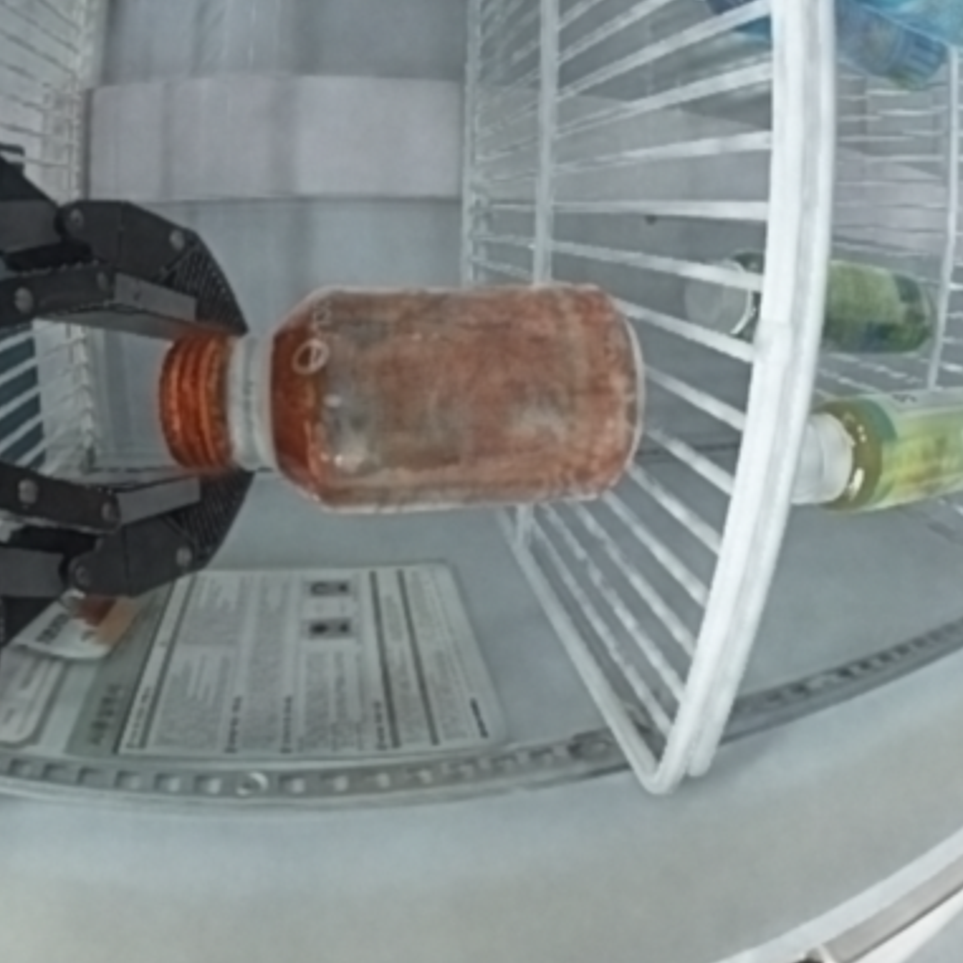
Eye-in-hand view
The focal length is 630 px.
The white capped green bottle at (938, 428) lies to the gripper's right.
In the gripper's forward direction, the gap from the tips to the white capped green bottle at (938, 428) measures seven centimetres.
